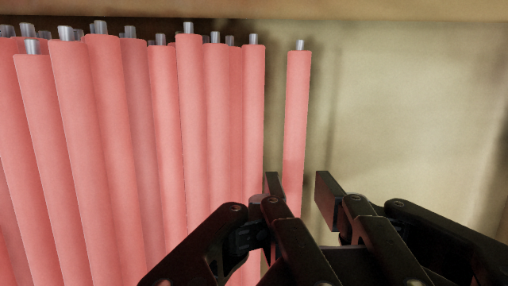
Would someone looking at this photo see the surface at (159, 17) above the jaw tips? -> Yes
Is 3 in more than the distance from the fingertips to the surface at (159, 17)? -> No
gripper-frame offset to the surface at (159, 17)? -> Left: 3.4 in, then up: 4.1 in, then forward: 0.8 in
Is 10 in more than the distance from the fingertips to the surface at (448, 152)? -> Yes
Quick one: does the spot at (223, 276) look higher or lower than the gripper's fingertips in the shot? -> Lower
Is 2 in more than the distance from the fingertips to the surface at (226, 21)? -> No
